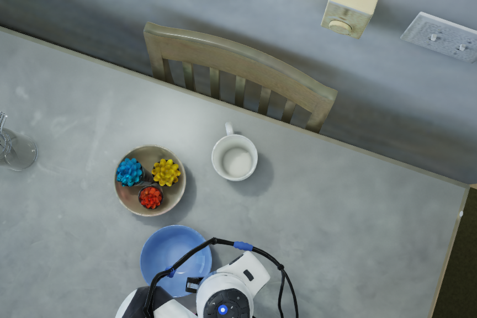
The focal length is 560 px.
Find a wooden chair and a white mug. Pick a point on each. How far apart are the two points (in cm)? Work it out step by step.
Wooden chair: at (207, 47), depth ≈ 116.7 cm
White mug: at (232, 158), depth ≈ 126.9 cm
Gap in the image plane ≈ 23.4 cm
Depth gap = 126.9 - 116.7 = 10.2 cm
Straight-line distance = sqrt(gap in the image plane^2 + depth gap^2) = sqrt(23.4^2 + 10.2^2) = 25.5 cm
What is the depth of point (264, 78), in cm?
121.1
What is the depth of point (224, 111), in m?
1.286
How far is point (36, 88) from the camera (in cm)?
127.5
